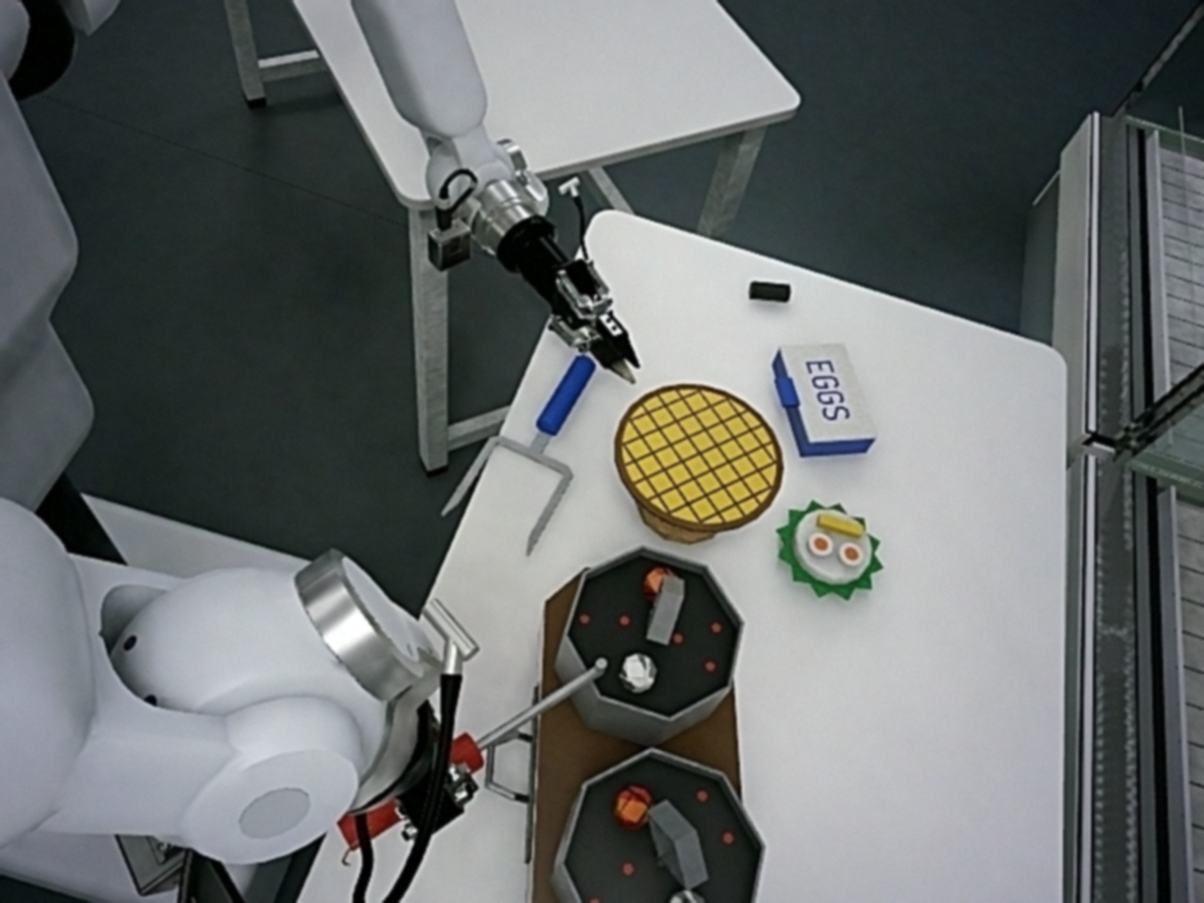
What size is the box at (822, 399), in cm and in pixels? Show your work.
Physical size ≈ 13.0 cm
Edge pixels: (803, 345), (842, 454)
Size in the image = √((842 − 803)² + (454 − 345)²) = 116 px
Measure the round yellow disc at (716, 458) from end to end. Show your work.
Physical size ≈ 16.0 cm
Edge pixels: (614, 458), (782, 458)
Size in the image = 782 − 614 = 168 px
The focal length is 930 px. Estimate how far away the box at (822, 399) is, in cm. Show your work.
Depth = focal length × physical size ÷ size in the image = 930 × 13.0 ÷ 116 = 104.2 cm
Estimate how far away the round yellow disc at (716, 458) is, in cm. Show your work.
Depth = focal length × physical size ÷ size in the image = 930 × 16.0 ÷ 168 = 88.6 cm
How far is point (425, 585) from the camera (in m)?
1.626
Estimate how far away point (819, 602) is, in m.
0.907
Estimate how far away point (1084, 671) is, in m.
1.368
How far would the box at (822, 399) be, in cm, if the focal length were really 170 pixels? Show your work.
Depth = focal length × physical size ÷ size in the image = 170 × 13.0 ÷ 116 = 19.1 cm
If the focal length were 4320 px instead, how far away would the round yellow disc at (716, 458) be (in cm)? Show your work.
Depth = focal length × physical size ÷ size in the image = 4320 × 16.0 ÷ 168 = 411.4 cm
